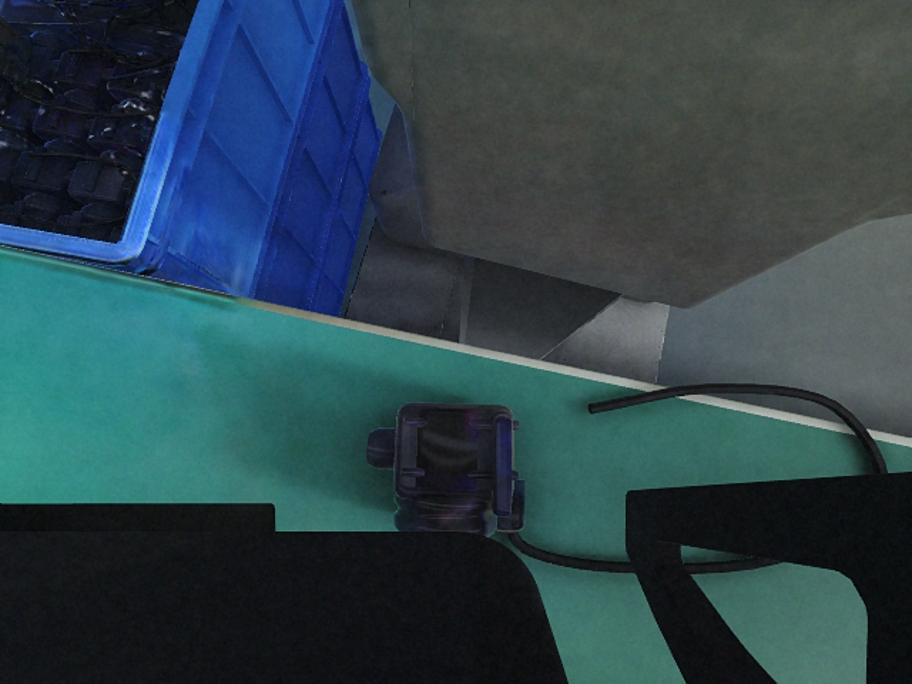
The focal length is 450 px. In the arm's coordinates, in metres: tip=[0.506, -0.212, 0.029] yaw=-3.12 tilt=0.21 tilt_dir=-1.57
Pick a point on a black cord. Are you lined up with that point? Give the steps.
Black cord: pixel (879, 468)
Where the gripper would land: (451, 500)
Error right in the image ≈ 0.170 m
Error up in the image ≈ 0.006 m
Image right, in the arm's axes = (cos(yaw), sin(yaw)) = (cos(-3.12), sin(-3.12)) = (-1.000, -0.022)
Image up, in the arm's axes = (-sin(yaw), cos(yaw)) = (0.022, -1.000)
Move = error right × image right + error up × image up = 0.170 × (-1.000, -0.022) + 0.006 × (0.022, -1.000) = (-0.170, -0.010) m
Goal = tip + move = (0.506, -0.212) + (-0.170, -0.010) = (0.336, -0.222) m
Distance to move = √((-0.170)² + (-0.010)²) = 0.170 m
Lined up (within 0.02 m)? 0.170 ≥ 0.02, so no
